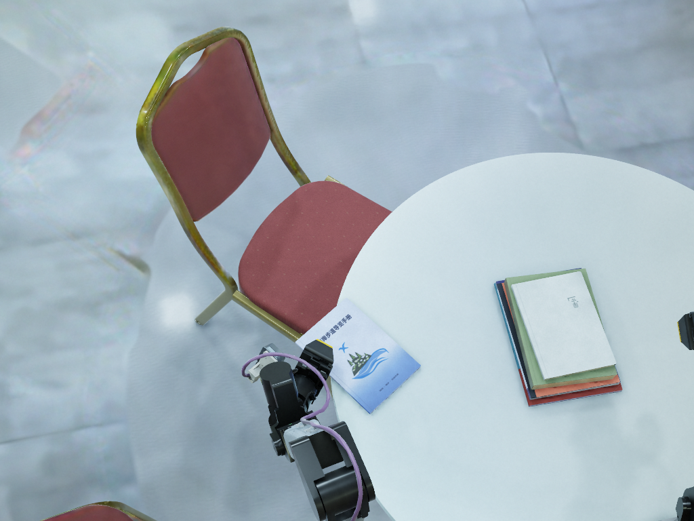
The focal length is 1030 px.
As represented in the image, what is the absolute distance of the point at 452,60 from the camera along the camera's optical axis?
340.3 cm

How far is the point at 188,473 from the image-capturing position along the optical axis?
2679mm

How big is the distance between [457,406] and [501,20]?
1.87m

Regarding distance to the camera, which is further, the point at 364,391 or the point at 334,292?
the point at 334,292

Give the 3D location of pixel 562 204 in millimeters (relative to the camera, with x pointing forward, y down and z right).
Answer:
(2249, -122, 470)

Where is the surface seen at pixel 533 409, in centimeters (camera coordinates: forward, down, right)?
(201.4, 29.0, 36.3)

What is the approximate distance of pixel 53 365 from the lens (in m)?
2.82

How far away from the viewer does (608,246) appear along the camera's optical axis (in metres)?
2.20

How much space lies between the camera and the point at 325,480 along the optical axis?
1523 mm

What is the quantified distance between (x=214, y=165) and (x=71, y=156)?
3.133ft

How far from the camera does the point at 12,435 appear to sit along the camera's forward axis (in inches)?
106.85

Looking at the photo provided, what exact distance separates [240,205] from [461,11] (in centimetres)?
106.8

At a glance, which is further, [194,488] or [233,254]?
[233,254]

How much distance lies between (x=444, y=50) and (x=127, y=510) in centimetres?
185.6

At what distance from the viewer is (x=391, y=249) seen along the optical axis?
85.81 inches

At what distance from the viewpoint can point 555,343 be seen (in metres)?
2.02
